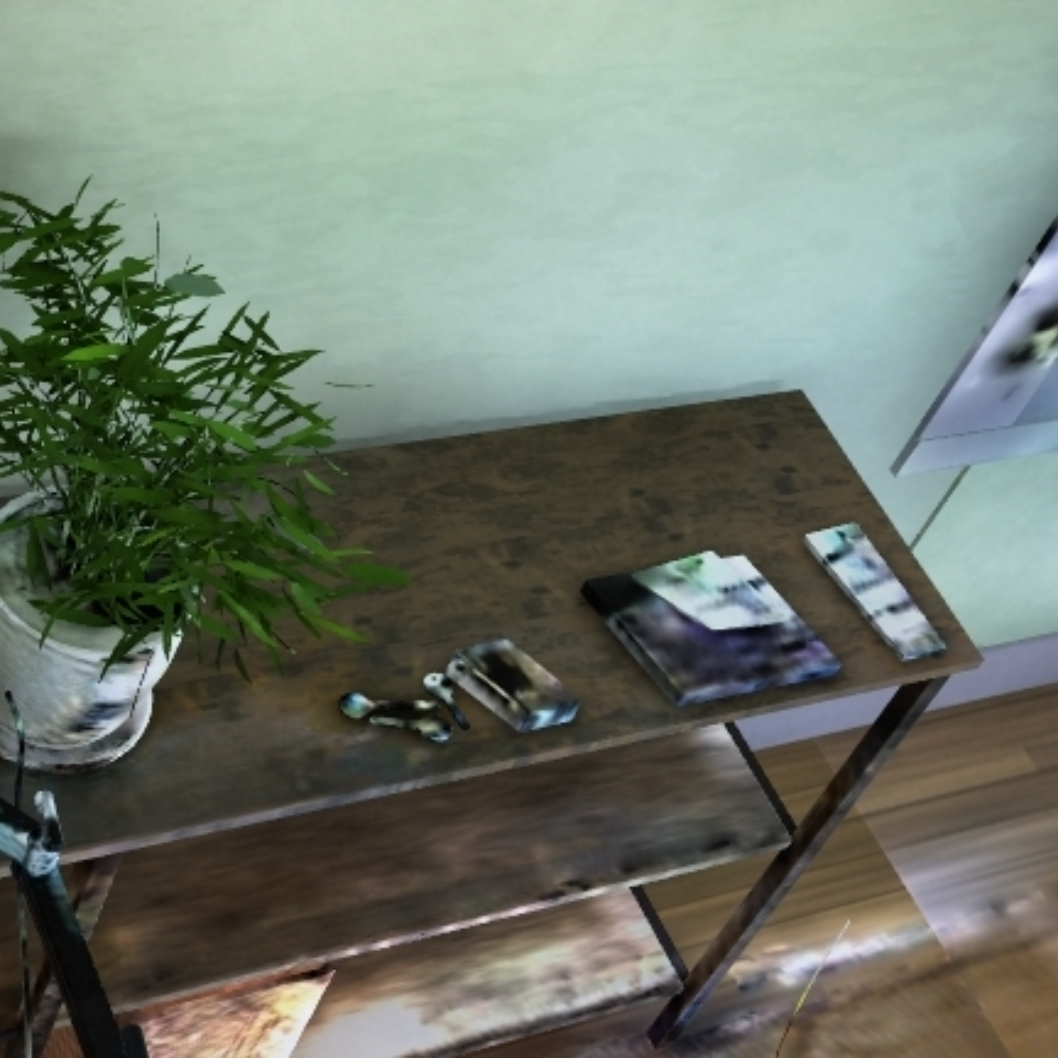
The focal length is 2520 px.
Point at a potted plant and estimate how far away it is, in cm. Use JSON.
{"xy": [79, 552], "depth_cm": 190.3}
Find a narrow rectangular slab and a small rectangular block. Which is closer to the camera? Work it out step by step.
Narrow rectangular slab: pixel (885, 589), depth: about 243.3 cm
Small rectangular block: pixel (544, 696), depth: about 217.6 cm
Depths: 217.6 < 243.3
Closer to the camera: small rectangular block
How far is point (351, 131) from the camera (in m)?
2.023
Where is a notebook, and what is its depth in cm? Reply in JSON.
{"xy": [694, 679], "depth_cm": 226.2}
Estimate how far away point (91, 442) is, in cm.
175.1
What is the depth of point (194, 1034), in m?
2.405
